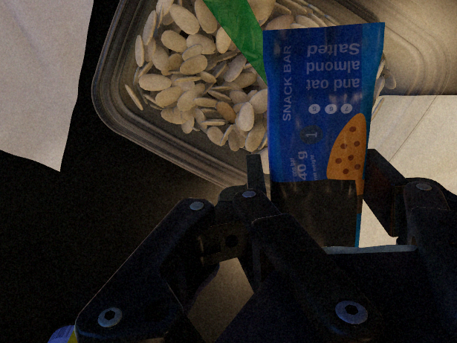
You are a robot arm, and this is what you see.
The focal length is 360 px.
Query: How far must you still advance to be level with the white napkin located at (15, 33)?
Result: Roughly 122 millimetres.
Query: Sideways move to line up with the white napkin located at (15, 33), please.
Result: Just about 200 millimetres left.
